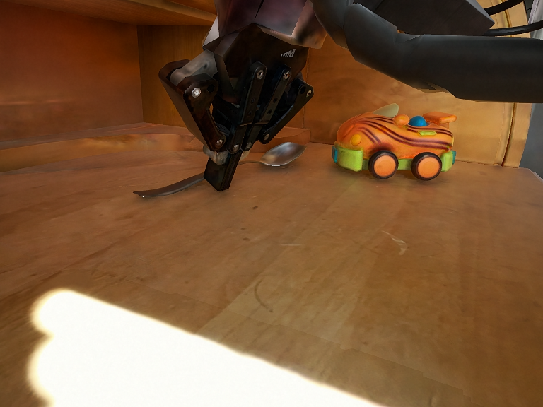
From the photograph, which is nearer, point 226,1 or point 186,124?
point 226,1

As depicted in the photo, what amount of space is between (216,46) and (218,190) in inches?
4.48

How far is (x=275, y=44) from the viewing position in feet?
0.730

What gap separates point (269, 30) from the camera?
197 mm

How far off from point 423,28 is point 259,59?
97 mm

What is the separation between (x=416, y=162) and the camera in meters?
0.345

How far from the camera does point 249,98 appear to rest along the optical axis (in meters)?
0.231

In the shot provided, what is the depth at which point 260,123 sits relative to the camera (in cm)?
25.9

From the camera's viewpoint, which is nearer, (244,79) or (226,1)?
(226,1)

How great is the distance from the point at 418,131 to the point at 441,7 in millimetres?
214

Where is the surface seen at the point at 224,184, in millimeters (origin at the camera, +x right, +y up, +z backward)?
(-37, 15, -285)

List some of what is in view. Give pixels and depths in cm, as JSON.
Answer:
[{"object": "orange toy car", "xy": [359, 143], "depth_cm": 35.2}, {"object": "spoon", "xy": [292, 151], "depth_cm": 40.7}]

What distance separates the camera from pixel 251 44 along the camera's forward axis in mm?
210

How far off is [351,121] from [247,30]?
19.9cm

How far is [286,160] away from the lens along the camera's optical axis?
0.395 meters

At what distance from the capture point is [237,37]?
0.202 metres

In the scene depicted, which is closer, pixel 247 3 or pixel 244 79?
pixel 247 3

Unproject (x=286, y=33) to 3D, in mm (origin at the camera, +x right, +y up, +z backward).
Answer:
(8, 92, -196)
